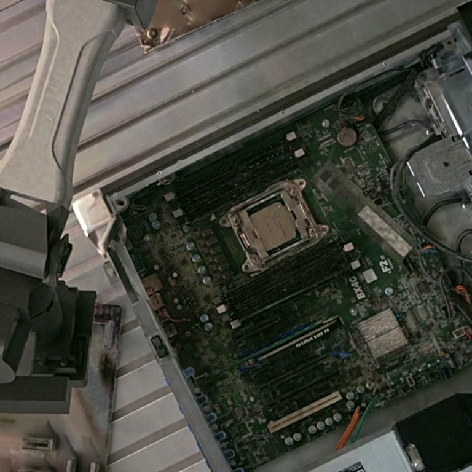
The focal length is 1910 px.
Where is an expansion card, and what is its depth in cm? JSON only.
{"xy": [267, 356], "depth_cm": 198.6}
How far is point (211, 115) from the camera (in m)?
2.098
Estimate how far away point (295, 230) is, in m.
2.058
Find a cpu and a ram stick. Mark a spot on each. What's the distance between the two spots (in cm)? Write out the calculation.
Cpu: at (273, 226), depth ≈ 205.6 cm
Ram stick: at (336, 273), depth ≈ 202.2 cm
Offset across the image ≈ 8.3 cm
Depth offset = 205.6 - 202.2 = 3.4 cm
Straight-line distance = √(offset across the image² + depth offset²) = √(8.3² + 3.4²) = 9.0 cm
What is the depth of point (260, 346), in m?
2.045
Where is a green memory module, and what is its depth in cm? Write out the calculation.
Location: (384, 228)
Edge pixels: (319, 170), (409, 254)
Size in pixels = √((409 - 319)² + (254 - 170)²) = 123 px
True size ≈ 13.3 cm
Distance = focal length · true size / size in pixels = 1910 · 13.3 / 123 = 206.5 cm
